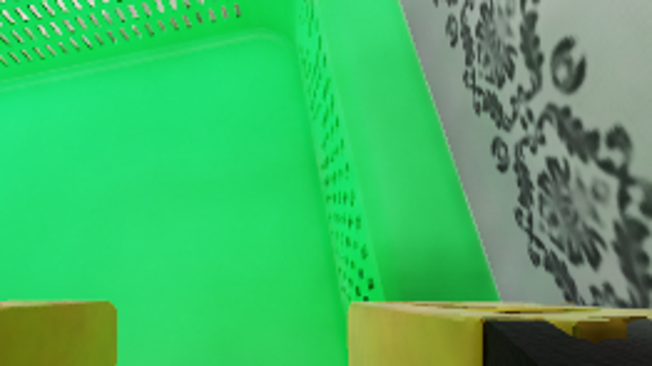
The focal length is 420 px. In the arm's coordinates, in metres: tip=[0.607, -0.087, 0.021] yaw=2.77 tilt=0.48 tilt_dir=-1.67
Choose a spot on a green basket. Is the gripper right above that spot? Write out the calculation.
Green basket: at (250, 202)
Going straight down, the gripper lands at: (300, 334)
Error right in the picture: about -0.025 m
Error up in the picture: about 0.058 m
Picture right, in the arm's axes = (cos(yaw), sin(yaw)) = (cos(2.77), sin(2.77)) = (-0.932, 0.363)
Picture up, in the arm's axes = (-sin(yaw), cos(yaw)) = (-0.363, -0.932)
Move = error right * picture right + error up * picture up = -0.025 * (-0.932, 0.363) + 0.058 * (-0.363, -0.932) = (0.002, -0.063) m
Goal = tip + move = (0.607, -0.087) + (0.002, -0.063) = (0.609, -0.150) m
Length of the move = sqrt(0.002^2 + (-0.063)^2) = 0.063 m
Lined up (within 0.02 m)? 0.063 >= 0.02, so no
